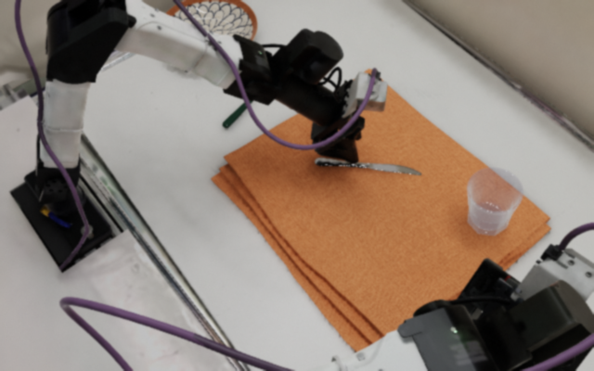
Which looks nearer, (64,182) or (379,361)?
(379,361)

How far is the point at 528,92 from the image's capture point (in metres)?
1.266

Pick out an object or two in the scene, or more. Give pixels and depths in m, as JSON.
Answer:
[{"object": "translucent drinking cup", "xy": [484, 186], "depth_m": 1.075}, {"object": "silver table knife", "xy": [391, 167], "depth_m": 1.166}]

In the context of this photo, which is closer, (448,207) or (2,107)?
(448,207)

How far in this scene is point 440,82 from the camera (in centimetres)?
128.2

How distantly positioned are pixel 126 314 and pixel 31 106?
0.917m

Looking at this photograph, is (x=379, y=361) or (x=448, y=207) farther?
(x=448, y=207)

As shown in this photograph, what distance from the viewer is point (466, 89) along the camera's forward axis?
1269mm

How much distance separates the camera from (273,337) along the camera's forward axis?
101.2cm

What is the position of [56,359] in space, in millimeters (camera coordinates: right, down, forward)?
(-366, 265, 1011)

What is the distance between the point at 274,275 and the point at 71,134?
0.379 metres

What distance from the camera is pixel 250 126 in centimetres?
124.2

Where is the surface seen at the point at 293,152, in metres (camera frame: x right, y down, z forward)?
(-0.006, -0.059, 1.193)

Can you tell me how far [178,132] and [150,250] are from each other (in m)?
0.239

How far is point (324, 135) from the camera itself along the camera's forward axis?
1059 mm

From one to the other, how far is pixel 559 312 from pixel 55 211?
2.754ft

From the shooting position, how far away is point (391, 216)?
1113 mm

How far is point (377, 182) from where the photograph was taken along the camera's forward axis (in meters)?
1.154
